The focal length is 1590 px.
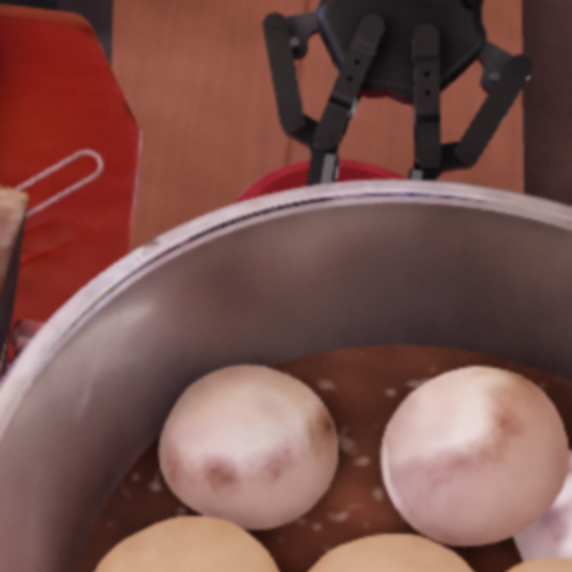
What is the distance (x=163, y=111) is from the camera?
2.017 m

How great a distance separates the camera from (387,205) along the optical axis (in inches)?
26.97

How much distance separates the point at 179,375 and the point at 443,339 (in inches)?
4.78

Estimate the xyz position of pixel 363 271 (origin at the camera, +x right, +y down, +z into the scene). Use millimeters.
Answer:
(33, -7, 695)

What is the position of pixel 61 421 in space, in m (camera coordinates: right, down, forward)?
(-0.089, 0.053, 0.624)

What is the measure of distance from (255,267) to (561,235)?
0.132 meters

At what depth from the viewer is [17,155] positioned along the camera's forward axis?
3.531ft

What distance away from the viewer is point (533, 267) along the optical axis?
2.286 ft

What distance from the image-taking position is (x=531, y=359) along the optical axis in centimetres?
70.6

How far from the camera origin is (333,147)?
2.543 feet

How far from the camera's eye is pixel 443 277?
0.700 m

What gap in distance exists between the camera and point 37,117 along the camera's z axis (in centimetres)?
109.9

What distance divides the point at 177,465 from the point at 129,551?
53 millimetres

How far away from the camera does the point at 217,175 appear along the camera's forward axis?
6.435 feet

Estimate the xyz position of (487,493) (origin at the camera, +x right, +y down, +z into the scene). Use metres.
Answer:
(0.078, 0.081, 0.627)
